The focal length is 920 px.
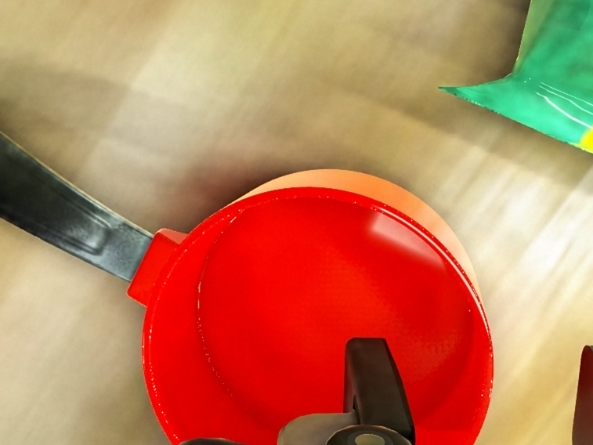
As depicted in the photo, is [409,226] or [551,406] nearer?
[409,226]

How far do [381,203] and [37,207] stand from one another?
74 millimetres

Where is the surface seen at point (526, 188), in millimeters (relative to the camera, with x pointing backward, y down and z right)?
(-227, -8, 57)

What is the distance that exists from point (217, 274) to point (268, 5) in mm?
65

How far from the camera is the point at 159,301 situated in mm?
193

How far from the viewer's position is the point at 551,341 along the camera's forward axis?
0.240m

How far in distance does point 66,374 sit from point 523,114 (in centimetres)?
12.8

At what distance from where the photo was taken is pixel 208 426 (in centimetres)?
21.1

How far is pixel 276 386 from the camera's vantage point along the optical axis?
0.226 meters

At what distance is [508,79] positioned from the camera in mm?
196

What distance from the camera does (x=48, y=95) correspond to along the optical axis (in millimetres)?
211

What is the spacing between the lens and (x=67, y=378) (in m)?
0.233

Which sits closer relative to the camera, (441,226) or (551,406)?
(441,226)

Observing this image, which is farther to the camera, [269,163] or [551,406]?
[551,406]

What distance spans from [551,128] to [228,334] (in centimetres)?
9.1

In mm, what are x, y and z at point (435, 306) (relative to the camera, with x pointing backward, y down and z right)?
(-216, 20, 33)

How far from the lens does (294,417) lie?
227mm
